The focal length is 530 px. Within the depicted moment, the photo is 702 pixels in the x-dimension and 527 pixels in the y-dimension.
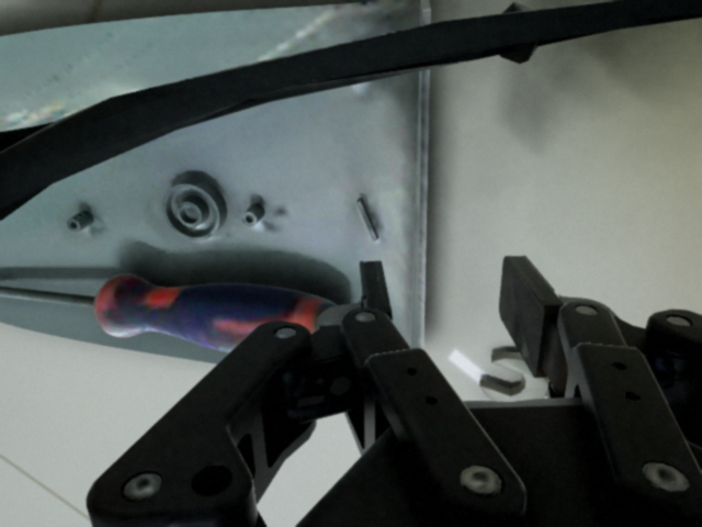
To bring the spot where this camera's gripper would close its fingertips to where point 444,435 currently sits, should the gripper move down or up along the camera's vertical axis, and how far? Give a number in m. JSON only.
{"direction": "down", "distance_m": 0.019}

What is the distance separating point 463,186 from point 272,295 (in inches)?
3.87

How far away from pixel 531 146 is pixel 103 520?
0.654ft

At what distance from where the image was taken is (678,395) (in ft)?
0.392

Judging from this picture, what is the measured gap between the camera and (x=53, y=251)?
0.935ft

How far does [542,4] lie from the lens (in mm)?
198

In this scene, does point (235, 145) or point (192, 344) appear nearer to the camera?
point (235, 145)

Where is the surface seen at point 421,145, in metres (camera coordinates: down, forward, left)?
(-0.038, 0.171, -0.023)

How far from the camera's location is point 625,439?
7.9 cm

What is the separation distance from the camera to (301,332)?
0.119 meters

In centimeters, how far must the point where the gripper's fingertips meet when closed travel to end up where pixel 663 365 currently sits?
7.0

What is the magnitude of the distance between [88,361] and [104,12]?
193 millimetres

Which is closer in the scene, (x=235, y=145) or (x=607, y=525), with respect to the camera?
(x=607, y=525)

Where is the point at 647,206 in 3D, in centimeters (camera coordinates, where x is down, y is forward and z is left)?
(-2.3, 21.8, -12.2)

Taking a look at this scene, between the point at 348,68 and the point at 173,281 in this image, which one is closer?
the point at 348,68

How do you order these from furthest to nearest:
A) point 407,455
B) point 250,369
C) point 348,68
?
point 250,369 → point 407,455 → point 348,68

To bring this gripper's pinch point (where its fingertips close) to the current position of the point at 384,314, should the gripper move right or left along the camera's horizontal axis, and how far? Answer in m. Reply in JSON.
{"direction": "left", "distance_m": 0.021}

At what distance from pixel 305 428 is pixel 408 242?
12.5cm

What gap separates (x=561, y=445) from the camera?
3.44 inches

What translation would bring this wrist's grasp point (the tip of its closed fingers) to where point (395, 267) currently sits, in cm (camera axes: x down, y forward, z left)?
(-0.5, 6.8, 0.9)

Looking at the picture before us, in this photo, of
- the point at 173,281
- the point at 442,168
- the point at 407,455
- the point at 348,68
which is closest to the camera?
the point at 348,68

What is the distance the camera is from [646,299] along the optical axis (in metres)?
0.233

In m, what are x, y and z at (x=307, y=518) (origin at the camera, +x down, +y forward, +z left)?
(0.037, 0.076, 0.006)

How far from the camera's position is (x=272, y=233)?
10.03 inches

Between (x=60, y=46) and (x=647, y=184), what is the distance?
0.247 metres

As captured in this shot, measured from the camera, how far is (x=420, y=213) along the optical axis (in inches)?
7.18

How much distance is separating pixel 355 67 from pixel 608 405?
66 mm
